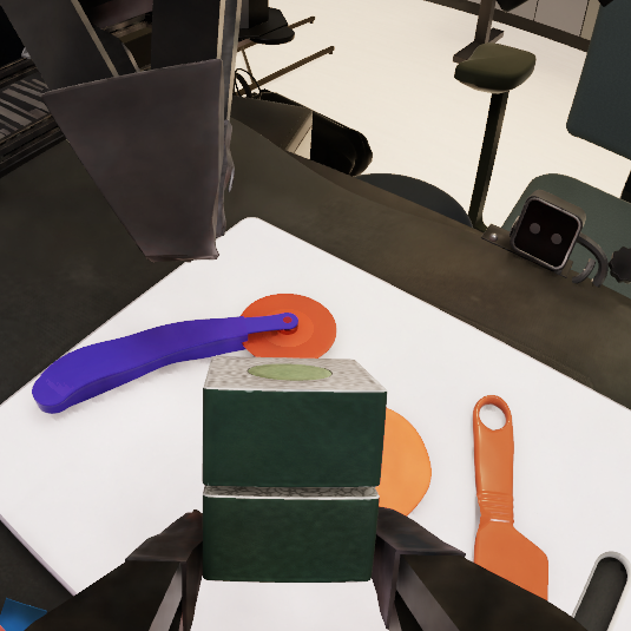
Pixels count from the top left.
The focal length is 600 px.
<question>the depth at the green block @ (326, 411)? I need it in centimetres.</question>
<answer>11.5 cm</answer>
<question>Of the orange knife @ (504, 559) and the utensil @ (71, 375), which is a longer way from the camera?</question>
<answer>The utensil</answer>
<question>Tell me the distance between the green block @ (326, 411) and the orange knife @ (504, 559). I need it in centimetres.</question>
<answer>20.6 cm</answer>
